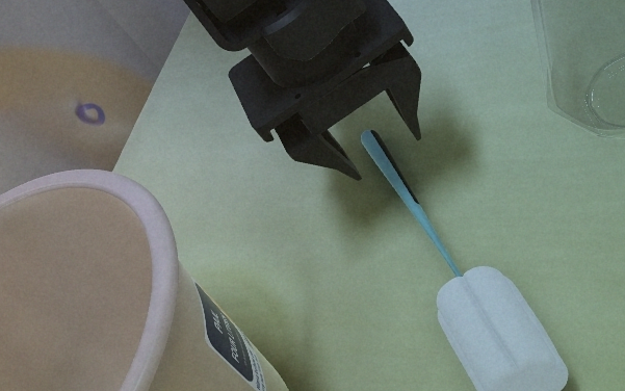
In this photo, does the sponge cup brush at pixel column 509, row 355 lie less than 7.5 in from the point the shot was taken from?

no

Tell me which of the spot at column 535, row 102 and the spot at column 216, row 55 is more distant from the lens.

spot at column 216, row 55

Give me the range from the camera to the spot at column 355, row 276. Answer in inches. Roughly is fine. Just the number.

23

